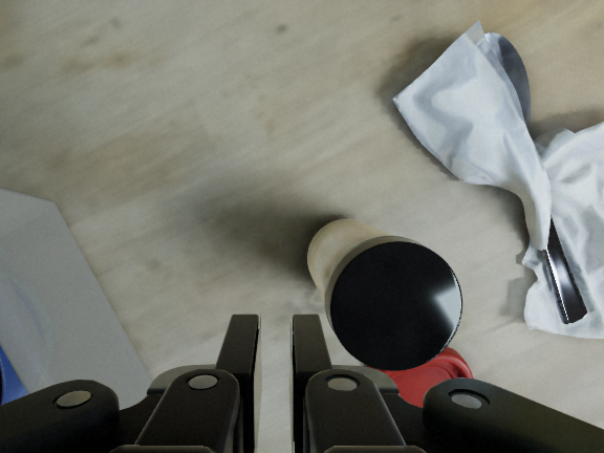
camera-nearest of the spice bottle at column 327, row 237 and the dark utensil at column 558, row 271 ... the spice bottle
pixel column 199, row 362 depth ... 10.3 inches
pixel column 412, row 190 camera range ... 10.3 inches
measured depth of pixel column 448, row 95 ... 9.3 inches
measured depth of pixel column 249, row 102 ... 9.7 inches
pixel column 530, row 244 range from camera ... 10.5 inches
